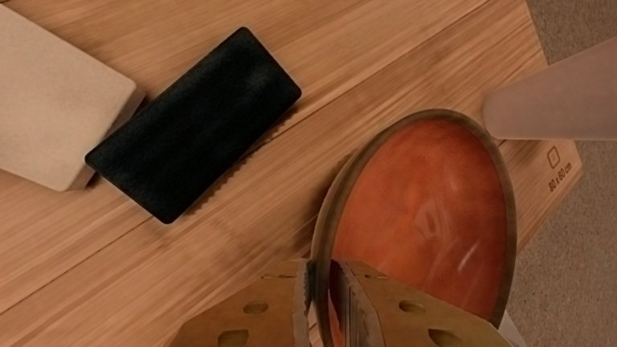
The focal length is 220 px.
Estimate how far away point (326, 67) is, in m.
0.203
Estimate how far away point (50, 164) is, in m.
0.126
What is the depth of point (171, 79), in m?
0.162
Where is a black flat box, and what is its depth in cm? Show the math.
Pixel: (188, 126)
Opposite edges: (124, 192), (276, 61)
Apparent size = √((276 − 124)² + (192 − 61)²) = 201 px
Physical size ≈ 12.8 cm
Distance = focal length × physical size / apparent size = 220 × 12.8 / 201 = 14.0 cm
